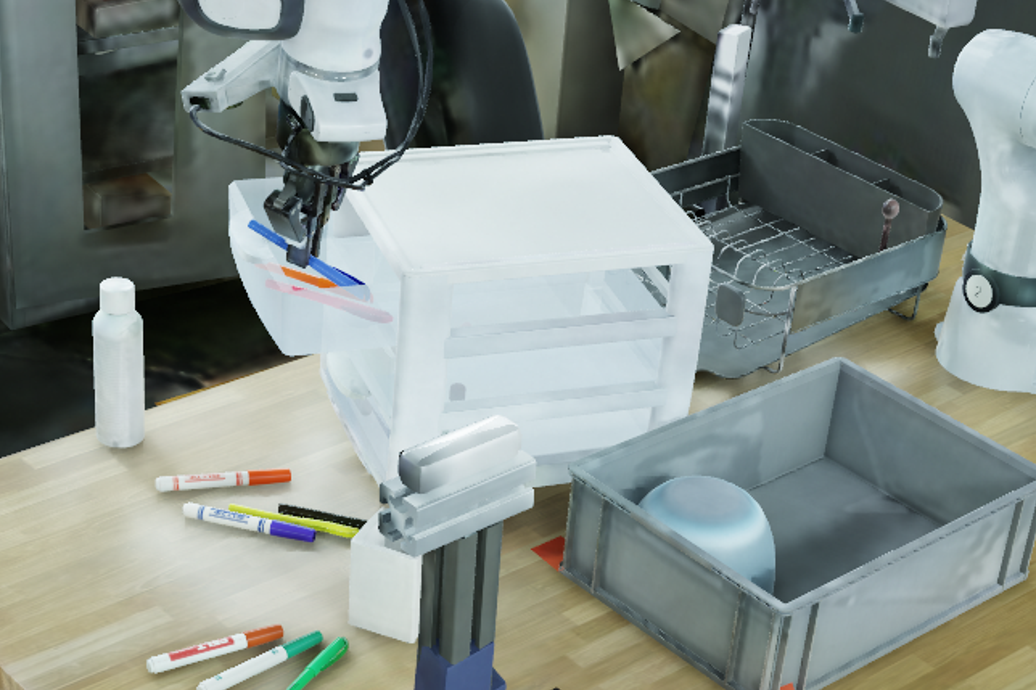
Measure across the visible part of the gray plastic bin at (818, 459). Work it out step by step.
True size ~ 44.3 cm
Edge pixels: (612, 611), (1012, 451)
Size in pixels = sqrt((1012 - 612)**2 + (611 - 451)**2) = 431 px
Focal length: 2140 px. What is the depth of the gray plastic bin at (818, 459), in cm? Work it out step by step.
Distance from the camera = focal length * true size / size in pixels = 2140 * 44.3 / 431 = 220.0 cm
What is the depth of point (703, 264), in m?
2.073
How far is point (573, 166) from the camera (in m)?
2.207
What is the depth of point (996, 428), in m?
2.447
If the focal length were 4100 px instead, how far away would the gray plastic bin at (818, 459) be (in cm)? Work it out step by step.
Distance from the camera = focal length * true size / size in pixels = 4100 * 44.3 / 431 = 421.4 cm
